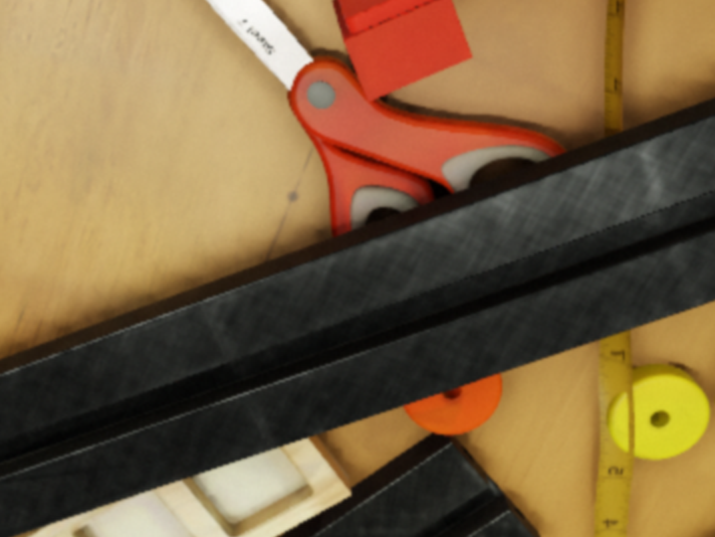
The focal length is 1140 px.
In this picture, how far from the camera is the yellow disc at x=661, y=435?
435mm
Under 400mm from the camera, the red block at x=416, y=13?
yes
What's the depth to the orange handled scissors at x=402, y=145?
382mm
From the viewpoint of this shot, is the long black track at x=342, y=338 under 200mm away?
no
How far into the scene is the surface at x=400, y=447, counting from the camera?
444mm
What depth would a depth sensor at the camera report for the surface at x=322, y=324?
388mm
